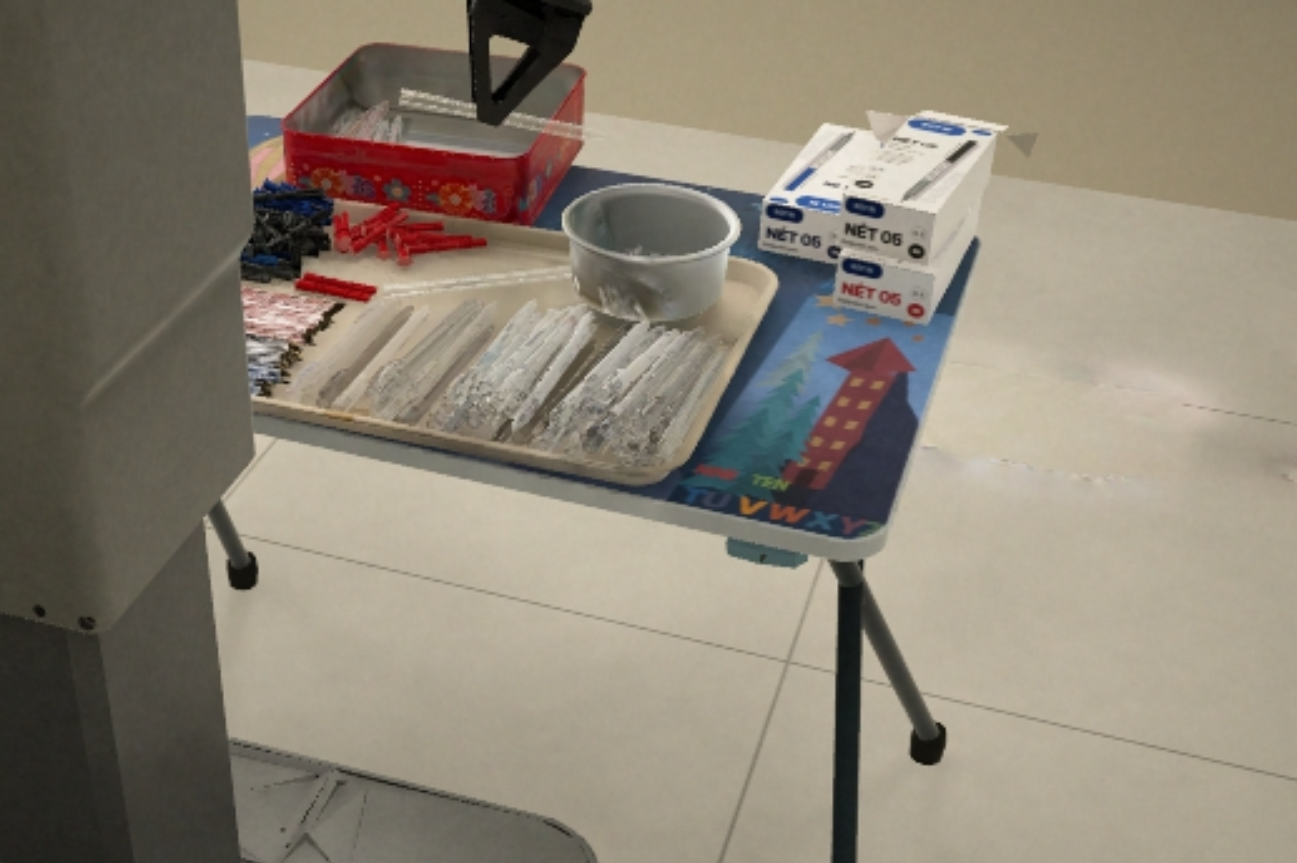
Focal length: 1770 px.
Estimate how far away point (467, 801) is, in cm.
111.4
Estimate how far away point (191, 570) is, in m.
0.877
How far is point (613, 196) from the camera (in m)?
1.182
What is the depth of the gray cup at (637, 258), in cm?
111.9
